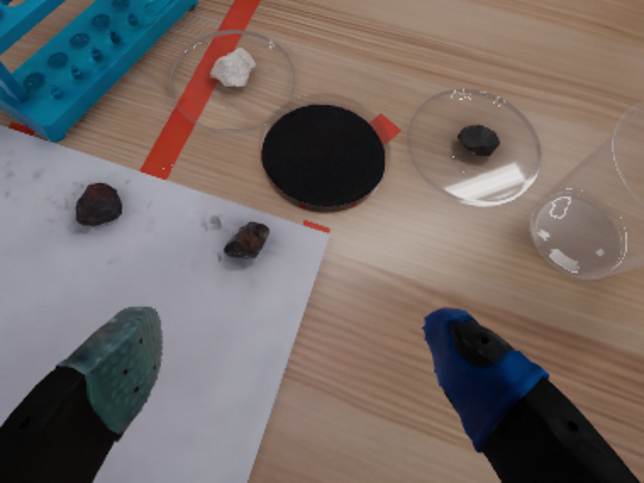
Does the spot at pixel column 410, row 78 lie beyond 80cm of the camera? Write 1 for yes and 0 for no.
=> 0
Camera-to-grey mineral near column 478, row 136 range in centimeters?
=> 30cm.
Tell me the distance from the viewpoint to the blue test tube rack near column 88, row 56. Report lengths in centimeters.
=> 30cm.
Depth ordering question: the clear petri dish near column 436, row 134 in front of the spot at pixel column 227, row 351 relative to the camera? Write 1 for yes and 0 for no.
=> 0
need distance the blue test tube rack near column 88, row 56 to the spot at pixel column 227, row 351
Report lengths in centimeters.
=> 23cm.
